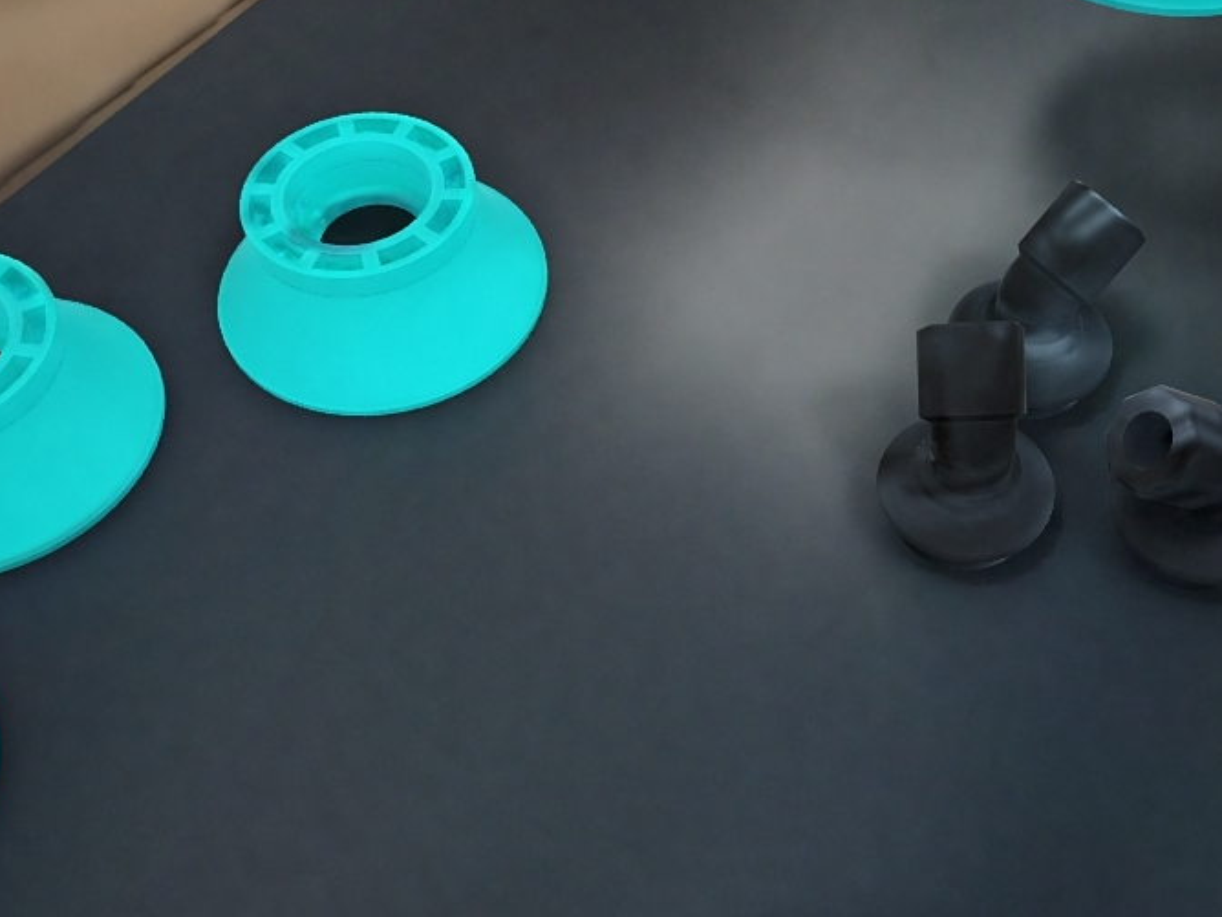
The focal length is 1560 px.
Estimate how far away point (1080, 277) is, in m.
0.263
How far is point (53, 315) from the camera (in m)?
0.264
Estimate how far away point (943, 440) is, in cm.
24.9
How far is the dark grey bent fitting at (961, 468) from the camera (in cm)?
25.7
